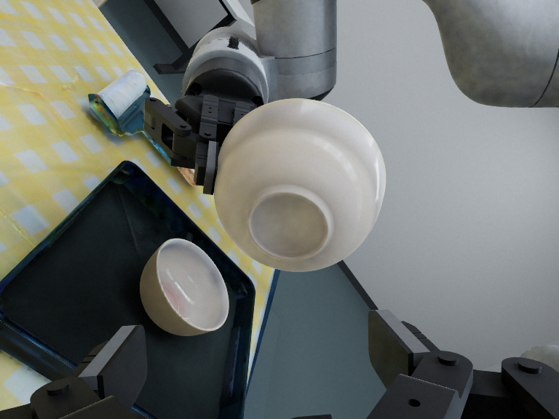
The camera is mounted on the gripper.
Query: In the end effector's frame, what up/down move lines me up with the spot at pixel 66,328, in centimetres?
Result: 7.4 down
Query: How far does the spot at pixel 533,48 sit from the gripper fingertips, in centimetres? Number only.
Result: 37.2
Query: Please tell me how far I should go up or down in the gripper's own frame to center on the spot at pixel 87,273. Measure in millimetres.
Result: 38 down
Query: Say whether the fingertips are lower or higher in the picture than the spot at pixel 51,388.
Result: Higher.
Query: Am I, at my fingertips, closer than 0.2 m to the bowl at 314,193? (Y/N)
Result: Y.
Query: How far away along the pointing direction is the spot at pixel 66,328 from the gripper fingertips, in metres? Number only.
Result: 0.187
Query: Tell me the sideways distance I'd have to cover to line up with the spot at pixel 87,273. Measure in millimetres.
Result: 174 to the left
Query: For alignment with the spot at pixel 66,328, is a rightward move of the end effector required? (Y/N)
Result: N.
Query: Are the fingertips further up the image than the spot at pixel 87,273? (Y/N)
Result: N.
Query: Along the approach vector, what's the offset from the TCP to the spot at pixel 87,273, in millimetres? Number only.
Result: 242
